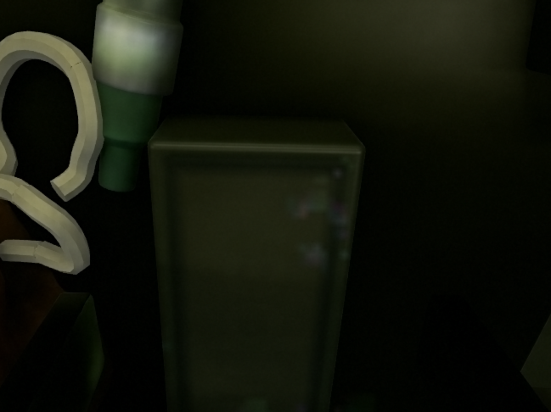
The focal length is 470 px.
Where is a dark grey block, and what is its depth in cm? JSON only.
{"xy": [289, 186], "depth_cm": 11.1}
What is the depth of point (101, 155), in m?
0.124
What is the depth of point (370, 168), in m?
0.141
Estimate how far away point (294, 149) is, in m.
0.107
